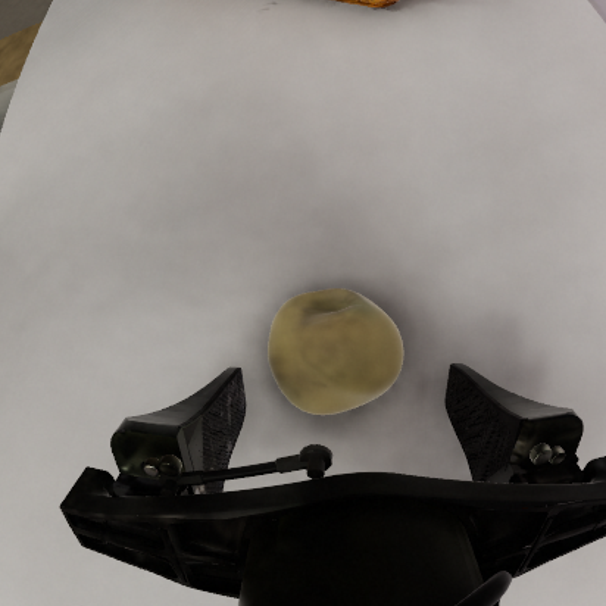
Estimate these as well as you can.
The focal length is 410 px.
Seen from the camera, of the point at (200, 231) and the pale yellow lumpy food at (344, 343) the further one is the point at (200, 231).
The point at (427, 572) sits 6 cm from the camera.
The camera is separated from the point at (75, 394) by 20 cm.
